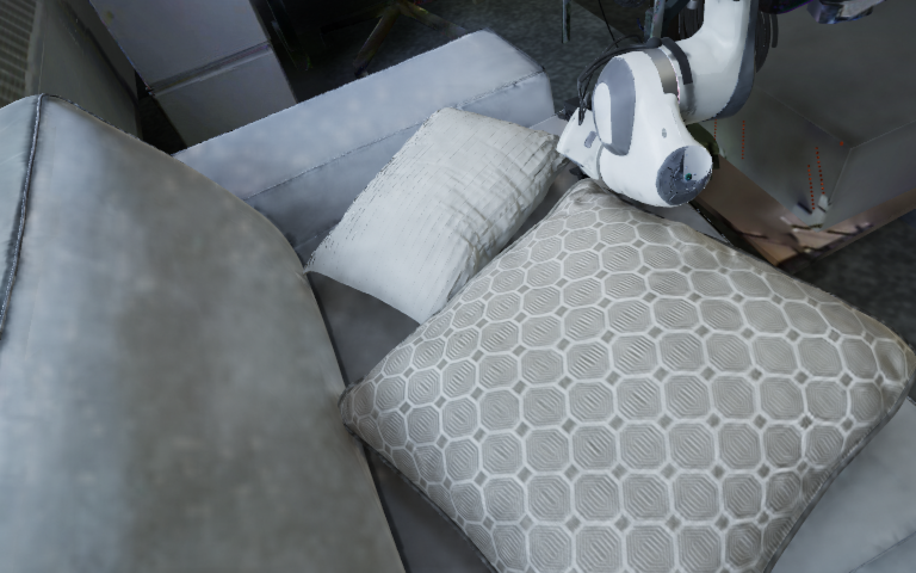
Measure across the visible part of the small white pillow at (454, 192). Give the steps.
Physical size ≈ 35.6 cm
Endpoints: (369, 293), (513, 123)
Size in the image = √((513 − 369)² + (293 − 123)²) = 223 px
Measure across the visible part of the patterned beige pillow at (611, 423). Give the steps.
Physical size ≈ 45.6 cm
Endpoints: (480, 559), (769, 263)
Size in the image = √((769 − 480)² + (559 − 263)²) = 414 px
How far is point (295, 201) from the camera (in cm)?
108.3
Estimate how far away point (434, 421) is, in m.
0.658
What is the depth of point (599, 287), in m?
0.665
